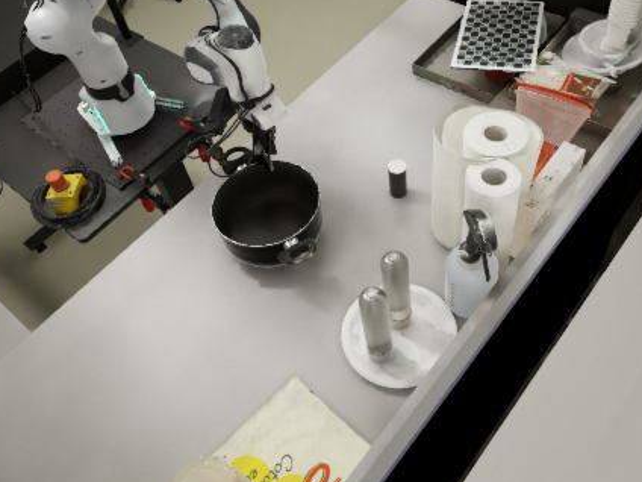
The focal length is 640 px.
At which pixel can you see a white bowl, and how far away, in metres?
(594,32), 1.558 metres

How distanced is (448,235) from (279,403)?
0.482 meters

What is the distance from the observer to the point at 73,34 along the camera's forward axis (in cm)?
133.9

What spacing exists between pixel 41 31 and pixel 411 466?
1169mm

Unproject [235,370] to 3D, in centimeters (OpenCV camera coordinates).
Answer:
(-16.9, 25.6, 127.4)

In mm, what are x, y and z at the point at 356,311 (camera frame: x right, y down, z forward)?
(72, 142, 1291)

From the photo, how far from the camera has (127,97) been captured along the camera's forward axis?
1.556 meters

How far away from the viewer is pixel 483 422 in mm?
1797

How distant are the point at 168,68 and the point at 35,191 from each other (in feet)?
1.702

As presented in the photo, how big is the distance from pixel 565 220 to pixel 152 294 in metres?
0.897

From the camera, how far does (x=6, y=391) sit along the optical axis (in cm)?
132.0

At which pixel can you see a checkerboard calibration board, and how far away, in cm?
(492, 25), 164.7 cm

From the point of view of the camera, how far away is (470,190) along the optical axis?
112.1 cm

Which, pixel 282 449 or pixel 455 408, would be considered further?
pixel 455 408

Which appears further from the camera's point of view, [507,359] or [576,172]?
[507,359]

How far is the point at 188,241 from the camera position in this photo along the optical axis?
1.485 m

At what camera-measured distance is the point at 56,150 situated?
1686 millimetres

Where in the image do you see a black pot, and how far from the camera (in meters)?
[265,211], 1.502 meters

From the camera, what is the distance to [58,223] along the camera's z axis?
4.969 ft

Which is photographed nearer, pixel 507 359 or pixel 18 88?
pixel 507 359
